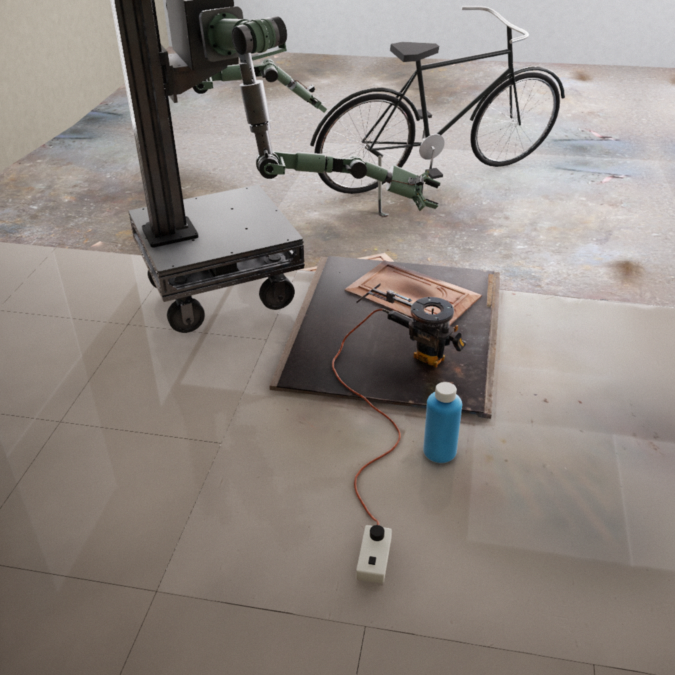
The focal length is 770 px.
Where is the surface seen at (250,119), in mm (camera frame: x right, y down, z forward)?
(-272, -683, 2412)

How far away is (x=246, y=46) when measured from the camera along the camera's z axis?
2300mm

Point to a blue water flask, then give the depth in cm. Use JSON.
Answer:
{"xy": [438, 423], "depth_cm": 245.1}

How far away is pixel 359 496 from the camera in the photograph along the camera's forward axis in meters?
2.443

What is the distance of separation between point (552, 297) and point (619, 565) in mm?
1398

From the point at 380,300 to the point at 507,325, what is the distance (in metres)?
0.537

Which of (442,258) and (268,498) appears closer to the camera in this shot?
(268,498)

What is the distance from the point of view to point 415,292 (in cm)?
329.7

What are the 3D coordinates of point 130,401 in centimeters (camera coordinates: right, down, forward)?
(-76.3, 23.6, 283.0)

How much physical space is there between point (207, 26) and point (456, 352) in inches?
58.06

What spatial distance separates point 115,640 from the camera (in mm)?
2063

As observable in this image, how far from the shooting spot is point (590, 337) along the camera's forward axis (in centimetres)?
311.4

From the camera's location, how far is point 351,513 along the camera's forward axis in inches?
94.45

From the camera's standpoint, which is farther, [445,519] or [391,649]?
[445,519]

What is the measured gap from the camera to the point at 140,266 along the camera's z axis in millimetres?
3584

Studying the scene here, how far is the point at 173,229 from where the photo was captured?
3.011m

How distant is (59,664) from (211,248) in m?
1.549
